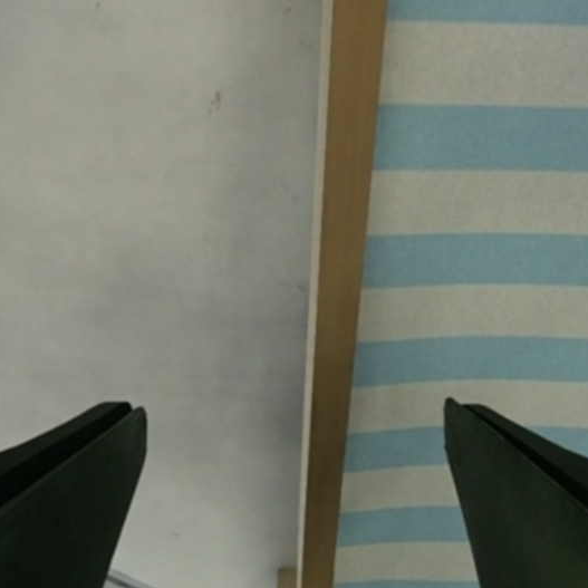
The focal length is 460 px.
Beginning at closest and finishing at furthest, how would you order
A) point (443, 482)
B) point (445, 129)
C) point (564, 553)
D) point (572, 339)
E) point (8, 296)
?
point (564, 553)
point (445, 129)
point (572, 339)
point (443, 482)
point (8, 296)

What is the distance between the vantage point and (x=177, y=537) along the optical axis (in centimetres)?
35.1

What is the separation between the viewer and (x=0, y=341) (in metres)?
0.284

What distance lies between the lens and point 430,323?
0.544ft

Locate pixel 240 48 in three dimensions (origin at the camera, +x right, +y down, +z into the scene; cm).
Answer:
(-2.5, -11.6, 21.5)

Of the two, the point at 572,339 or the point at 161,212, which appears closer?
the point at 572,339

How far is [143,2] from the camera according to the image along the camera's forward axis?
208mm

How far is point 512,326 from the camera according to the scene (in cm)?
16.9

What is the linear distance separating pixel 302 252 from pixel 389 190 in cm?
11.7

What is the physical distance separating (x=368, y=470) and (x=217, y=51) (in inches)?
7.85

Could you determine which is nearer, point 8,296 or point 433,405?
point 433,405

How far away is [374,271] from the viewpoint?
154 millimetres

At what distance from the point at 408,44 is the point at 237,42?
0.119 m

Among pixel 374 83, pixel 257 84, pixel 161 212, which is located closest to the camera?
pixel 374 83

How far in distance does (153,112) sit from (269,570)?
1.103ft

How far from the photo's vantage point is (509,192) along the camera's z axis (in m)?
0.147

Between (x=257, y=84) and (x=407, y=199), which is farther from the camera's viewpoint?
(x=257, y=84)

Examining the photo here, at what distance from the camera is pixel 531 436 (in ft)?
0.246

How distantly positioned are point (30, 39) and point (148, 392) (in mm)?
203

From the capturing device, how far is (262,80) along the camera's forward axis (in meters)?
0.220

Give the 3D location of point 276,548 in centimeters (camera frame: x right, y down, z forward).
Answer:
(-1.3, 19.0, 35.4)

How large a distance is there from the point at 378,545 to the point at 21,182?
0.819 feet

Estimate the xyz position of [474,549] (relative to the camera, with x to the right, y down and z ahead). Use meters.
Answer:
(0.032, 0.045, 0.083)
